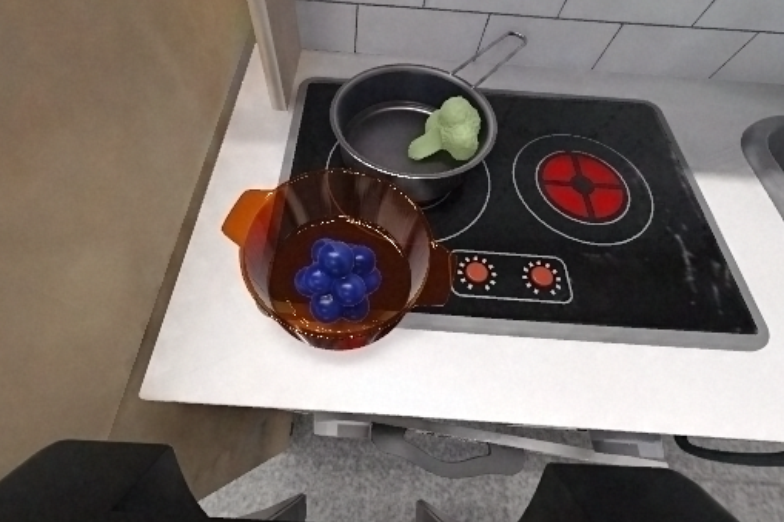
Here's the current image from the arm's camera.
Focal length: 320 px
How far away from the viewer does the blue toy grapes sit? (Unit: mm) Reply in plain English.
Roughly 144mm from the viewpoint.
width check, the blue toy grapes vs 70mm: is it wider
No
